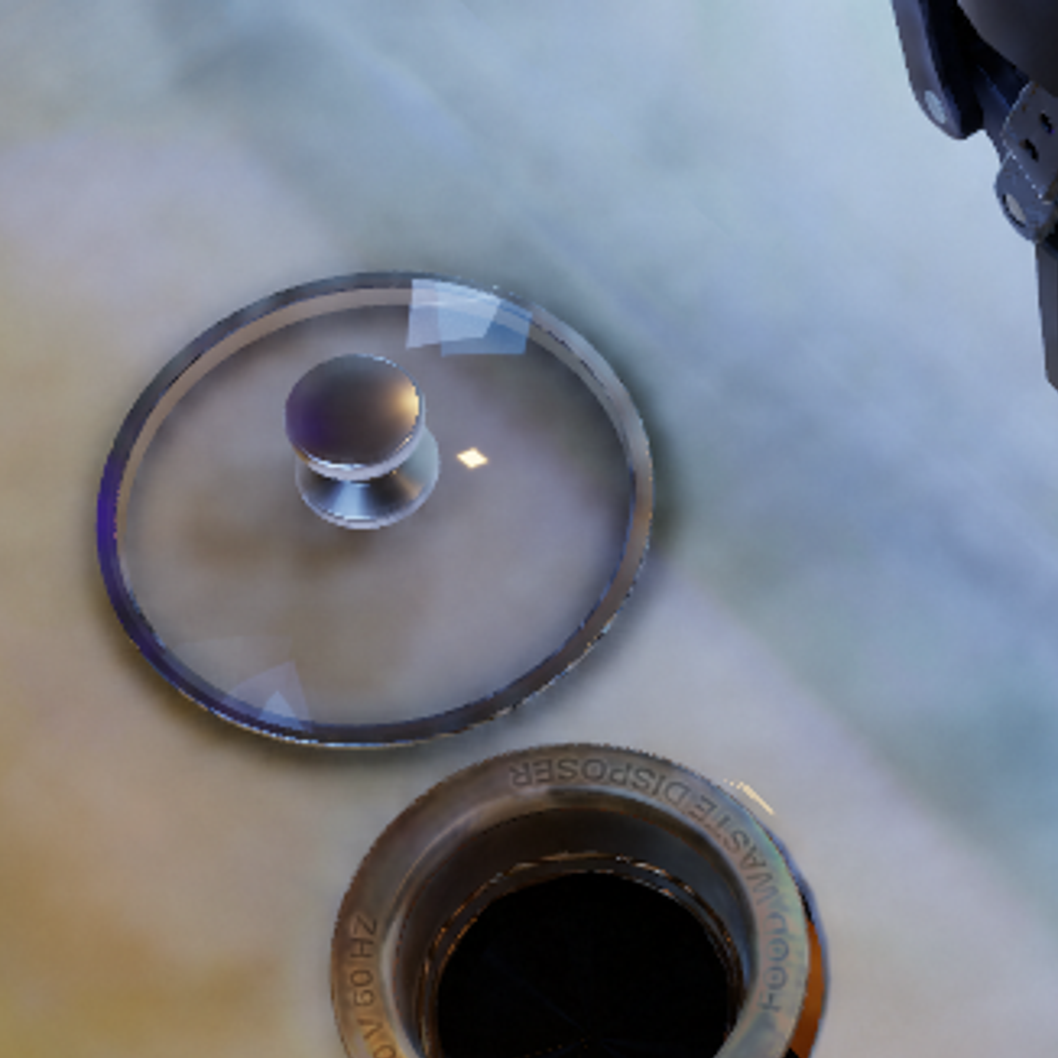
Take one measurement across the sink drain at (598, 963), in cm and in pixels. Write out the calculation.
Real size ≈ 11.5 cm
Edge pixels: (331, 963), (811, 963)
Size in pixels = 811 − 331 = 480 px
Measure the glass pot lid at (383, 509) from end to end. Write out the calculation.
Real size ≈ 14.6 cm
Edge pixels: (98, 509), (655, 509)
Size in pixels = 655 − 98 = 557 px
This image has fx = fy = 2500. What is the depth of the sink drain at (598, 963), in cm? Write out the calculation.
Distance from the camera = focal length × real size / size in pixels = 2500 × 11.5 / 480 = 59.9 cm
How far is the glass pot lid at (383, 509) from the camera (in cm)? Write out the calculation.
Distance from the camera = focal length × real size / size in pixels = 2500 × 14.6 / 557 = 65.5 cm
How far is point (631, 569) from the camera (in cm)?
64.2
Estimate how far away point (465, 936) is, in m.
0.640
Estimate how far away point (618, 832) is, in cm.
63.7
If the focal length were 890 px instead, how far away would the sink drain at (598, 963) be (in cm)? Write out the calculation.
Distance from the camera = focal length × real size / size in pixels = 890 × 11.5 / 480 = 21.3 cm
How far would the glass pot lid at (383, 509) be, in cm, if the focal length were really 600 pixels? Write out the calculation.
Distance from the camera = focal length × real size / size in pixels = 600 × 14.6 / 557 = 15.7 cm
